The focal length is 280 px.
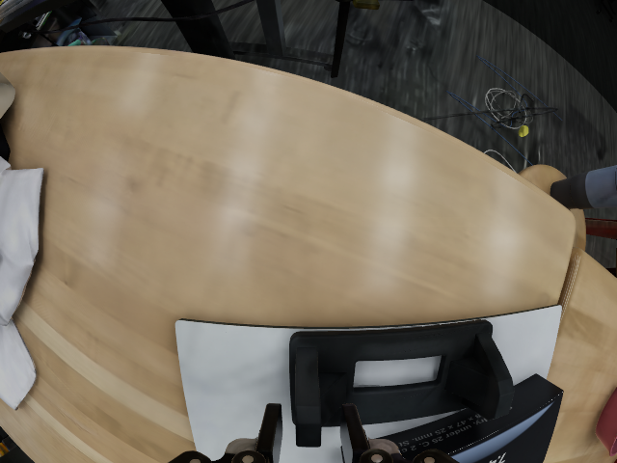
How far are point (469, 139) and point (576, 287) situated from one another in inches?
49.09

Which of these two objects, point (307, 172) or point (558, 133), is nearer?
point (307, 172)

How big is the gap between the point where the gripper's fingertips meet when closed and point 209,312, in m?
0.090

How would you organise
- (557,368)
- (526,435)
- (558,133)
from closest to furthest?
(526,435)
(557,368)
(558,133)

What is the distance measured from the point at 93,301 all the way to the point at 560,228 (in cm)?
38.0

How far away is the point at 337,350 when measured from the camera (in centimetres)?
14.9

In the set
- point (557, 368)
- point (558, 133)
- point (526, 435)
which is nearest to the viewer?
point (526, 435)

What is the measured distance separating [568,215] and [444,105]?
4.115 ft

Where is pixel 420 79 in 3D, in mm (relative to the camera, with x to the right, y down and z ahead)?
(560, -757, 1166)

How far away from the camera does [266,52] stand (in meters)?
1.093

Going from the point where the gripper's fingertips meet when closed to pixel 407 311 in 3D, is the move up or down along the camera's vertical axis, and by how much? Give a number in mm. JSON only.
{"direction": "up", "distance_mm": 43}

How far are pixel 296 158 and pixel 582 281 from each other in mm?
274

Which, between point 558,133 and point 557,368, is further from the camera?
point 558,133

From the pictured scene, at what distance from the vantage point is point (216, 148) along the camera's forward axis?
16.5 centimetres

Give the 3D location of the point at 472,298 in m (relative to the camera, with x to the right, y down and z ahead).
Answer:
(0.113, 0.046, 0.164)

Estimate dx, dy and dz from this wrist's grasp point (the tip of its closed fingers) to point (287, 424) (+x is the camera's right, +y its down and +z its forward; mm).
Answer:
(-16, 39, 41)

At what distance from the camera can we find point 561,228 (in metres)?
0.164

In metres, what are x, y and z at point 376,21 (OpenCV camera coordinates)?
(0.367, -1.132, 1.172)

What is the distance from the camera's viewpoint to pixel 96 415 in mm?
165

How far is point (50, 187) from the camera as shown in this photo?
0.166 meters

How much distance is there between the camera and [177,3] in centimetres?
35.2

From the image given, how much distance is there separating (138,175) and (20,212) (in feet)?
0.476

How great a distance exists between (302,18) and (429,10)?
0.772 metres

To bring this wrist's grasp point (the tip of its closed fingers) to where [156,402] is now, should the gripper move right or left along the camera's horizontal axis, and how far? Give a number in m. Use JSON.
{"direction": "left", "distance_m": 0.119}

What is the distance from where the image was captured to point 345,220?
6.48 inches

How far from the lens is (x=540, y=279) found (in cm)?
16.3

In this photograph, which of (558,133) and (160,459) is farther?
(558,133)
